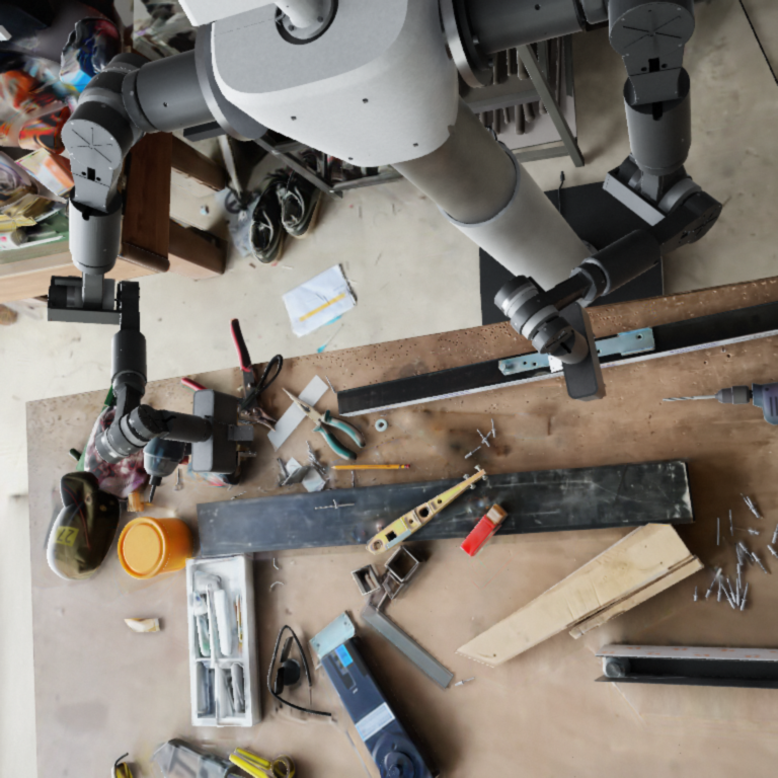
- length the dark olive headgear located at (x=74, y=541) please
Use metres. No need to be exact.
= 0.2
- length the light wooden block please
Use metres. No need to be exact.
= 0.4
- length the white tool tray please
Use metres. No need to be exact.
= 0.3
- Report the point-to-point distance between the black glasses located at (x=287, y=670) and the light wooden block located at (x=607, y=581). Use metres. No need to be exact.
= 0.7
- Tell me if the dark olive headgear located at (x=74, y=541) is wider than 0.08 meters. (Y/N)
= Y
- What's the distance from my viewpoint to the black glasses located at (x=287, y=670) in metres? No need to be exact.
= 1.7
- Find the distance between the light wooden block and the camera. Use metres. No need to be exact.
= 1.4
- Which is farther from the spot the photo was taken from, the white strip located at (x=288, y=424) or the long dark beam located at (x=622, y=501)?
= white strip
